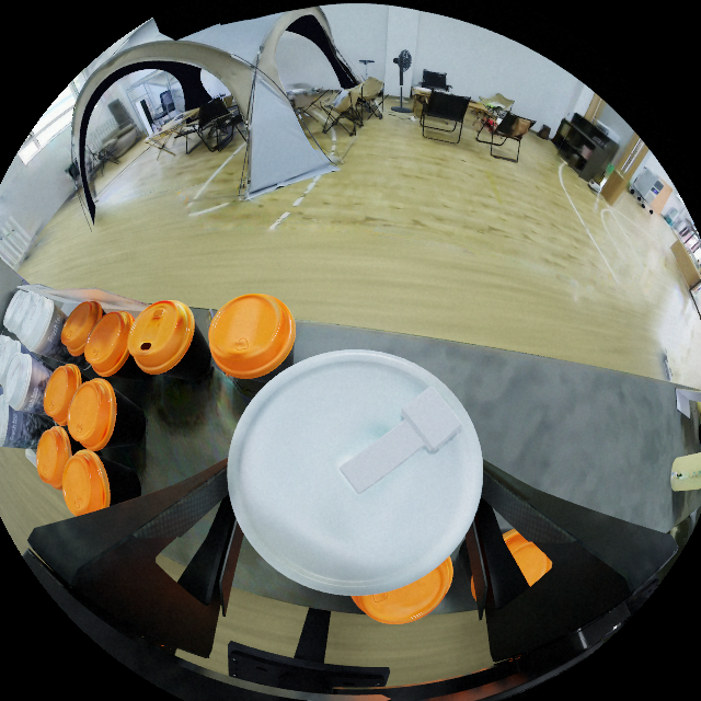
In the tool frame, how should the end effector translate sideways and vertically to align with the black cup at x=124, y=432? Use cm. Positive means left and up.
27.4, -9.4
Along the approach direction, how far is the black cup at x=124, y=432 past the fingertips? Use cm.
10.6
